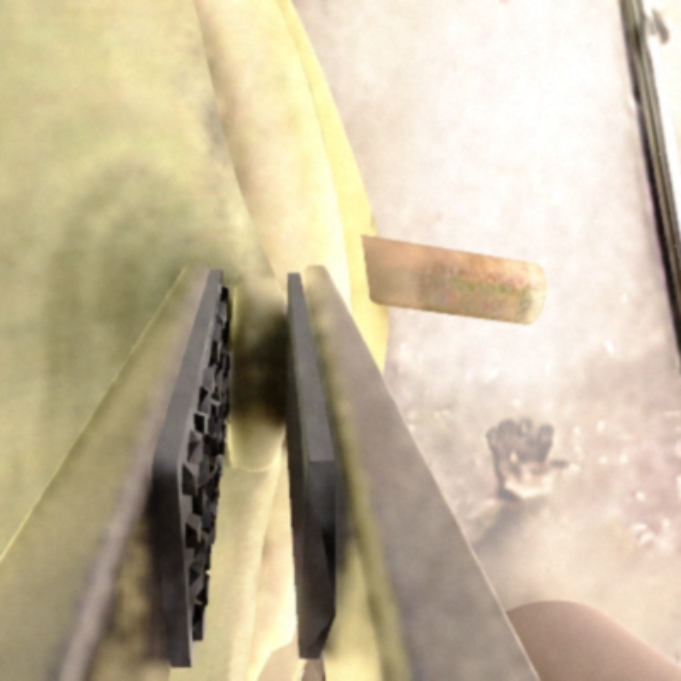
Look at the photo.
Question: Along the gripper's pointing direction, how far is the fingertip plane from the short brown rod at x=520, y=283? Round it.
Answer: 9 cm

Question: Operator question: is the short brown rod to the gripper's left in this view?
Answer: No

